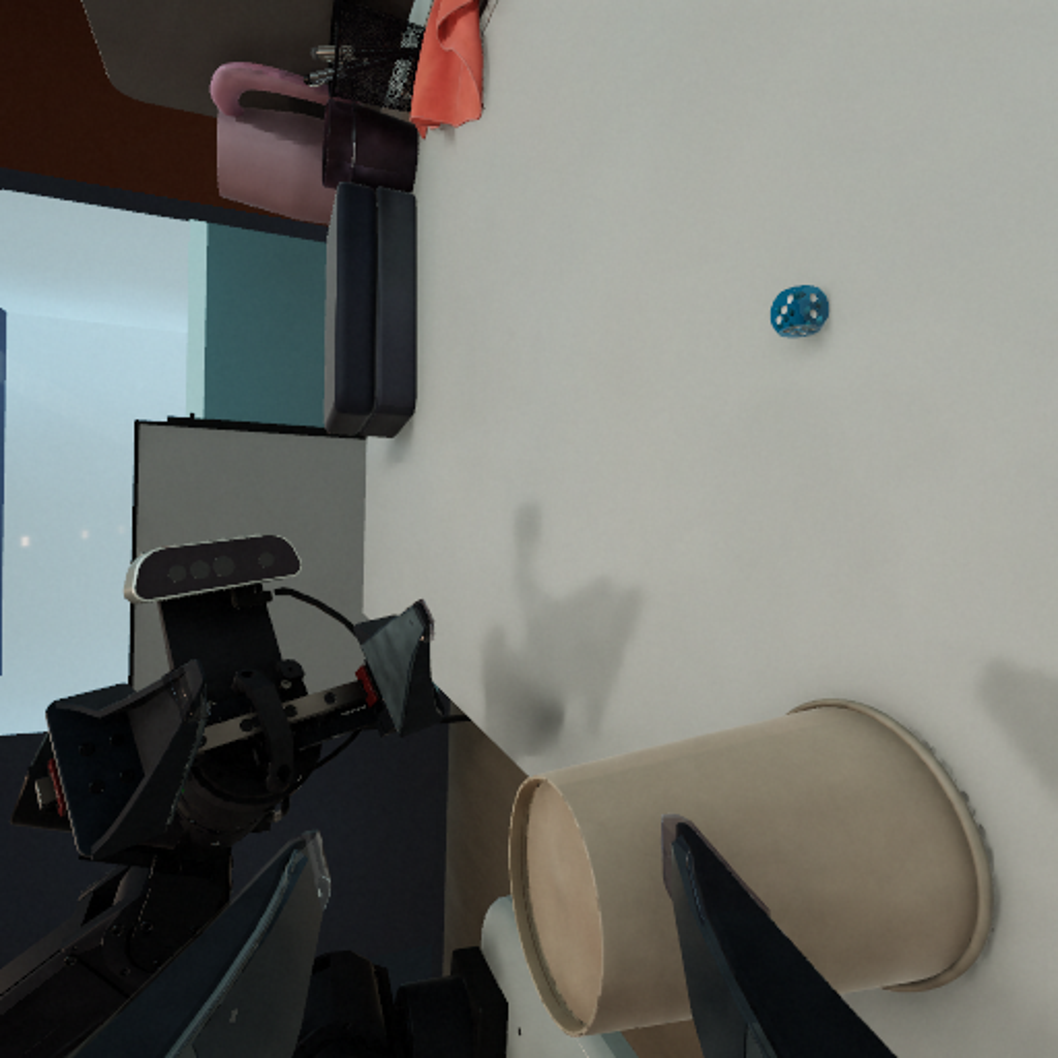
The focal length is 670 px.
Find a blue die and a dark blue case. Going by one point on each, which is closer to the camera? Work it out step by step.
Blue die: at (808, 302), depth ≈ 19.8 cm
Dark blue case: at (358, 298), depth ≈ 72.6 cm
Depths: 19.8 < 72.6
Closer: blue die
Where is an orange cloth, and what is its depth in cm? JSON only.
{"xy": [441, 89], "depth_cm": 59.5}
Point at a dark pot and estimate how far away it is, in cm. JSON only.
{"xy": [354, 147], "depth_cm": 72.3}
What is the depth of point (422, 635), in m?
0.283
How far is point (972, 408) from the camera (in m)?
0.160
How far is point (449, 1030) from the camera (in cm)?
43.2
